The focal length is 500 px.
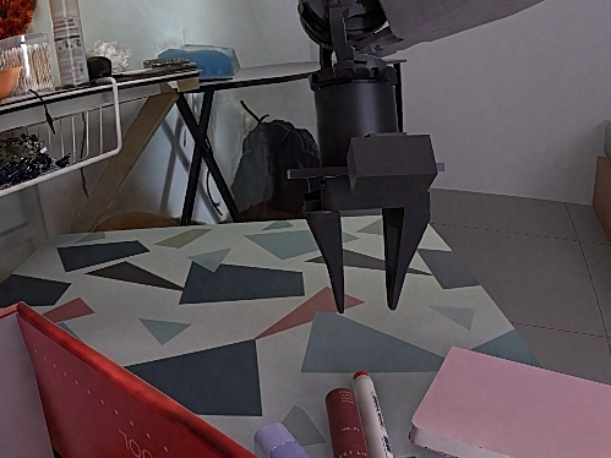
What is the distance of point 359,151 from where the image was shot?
0.249 meters

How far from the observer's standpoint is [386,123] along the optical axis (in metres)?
0.323

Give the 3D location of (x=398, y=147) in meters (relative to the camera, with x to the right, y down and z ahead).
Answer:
(0.048, -0.041, 0.251)

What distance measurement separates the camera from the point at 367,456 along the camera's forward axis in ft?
0.937

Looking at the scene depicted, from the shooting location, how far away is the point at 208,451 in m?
0.157

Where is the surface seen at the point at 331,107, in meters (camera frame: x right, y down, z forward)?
(0.019, -0.080, 0.324)

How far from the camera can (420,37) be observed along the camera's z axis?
309 mm

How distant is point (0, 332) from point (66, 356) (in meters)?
0.063

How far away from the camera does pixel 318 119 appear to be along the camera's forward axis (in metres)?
0.337

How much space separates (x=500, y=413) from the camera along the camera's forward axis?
11.89 inches

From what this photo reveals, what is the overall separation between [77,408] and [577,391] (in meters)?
0.330

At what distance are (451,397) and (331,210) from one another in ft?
0.495

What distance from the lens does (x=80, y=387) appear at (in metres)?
0.218

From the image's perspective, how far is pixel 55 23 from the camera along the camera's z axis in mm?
584

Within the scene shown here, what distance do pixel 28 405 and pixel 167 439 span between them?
0.449 feet

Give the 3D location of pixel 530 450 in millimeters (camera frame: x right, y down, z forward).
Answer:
(145, 129, 268)
